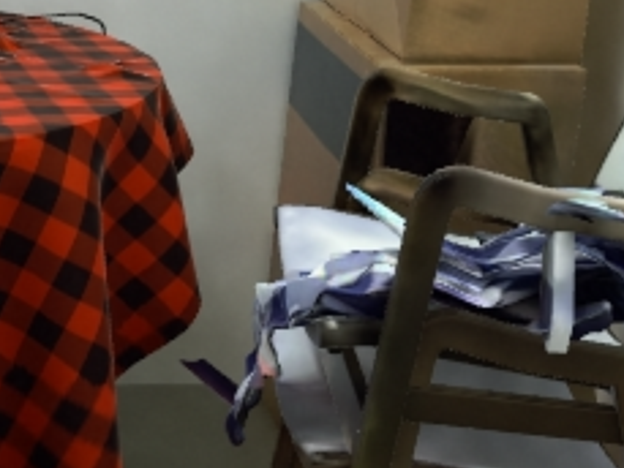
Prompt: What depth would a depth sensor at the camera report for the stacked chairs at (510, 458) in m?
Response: 1.74 m

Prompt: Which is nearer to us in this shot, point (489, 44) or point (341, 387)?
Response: point (341, 387)

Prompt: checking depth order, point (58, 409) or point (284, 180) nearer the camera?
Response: point (58, 409)

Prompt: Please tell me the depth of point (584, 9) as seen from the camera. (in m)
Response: 2.13 m

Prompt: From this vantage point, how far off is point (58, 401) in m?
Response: 1.76 m

